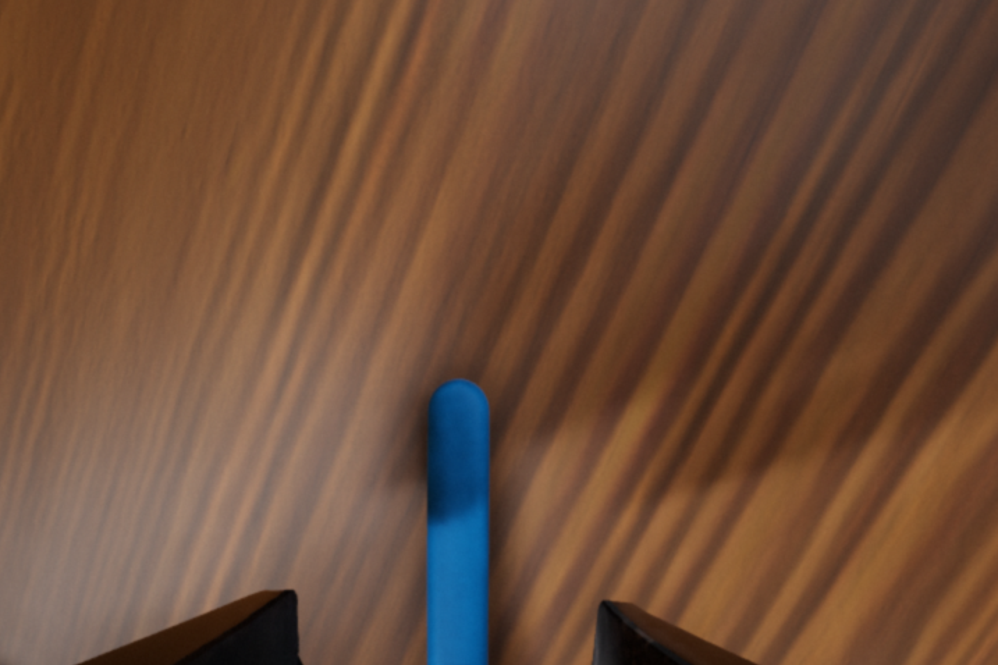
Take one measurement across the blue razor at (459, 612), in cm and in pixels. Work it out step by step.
True span ≈ 1.0 cm
Endpoints: (427, 612), (488, 612)
Apparent span = 488 - 427 = 61 px
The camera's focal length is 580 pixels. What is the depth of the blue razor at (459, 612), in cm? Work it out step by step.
Distance = focal length * true span / apparent span = 580 * 1.0 / 61 = 9.5 cm
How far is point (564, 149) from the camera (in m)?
0.09
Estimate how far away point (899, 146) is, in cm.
9.1
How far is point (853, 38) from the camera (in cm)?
8.7
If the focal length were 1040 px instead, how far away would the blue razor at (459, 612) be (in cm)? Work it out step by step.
Distance = focal length * true span / apparent span = 1040 * 1.0 / 61 = 17.0 cm
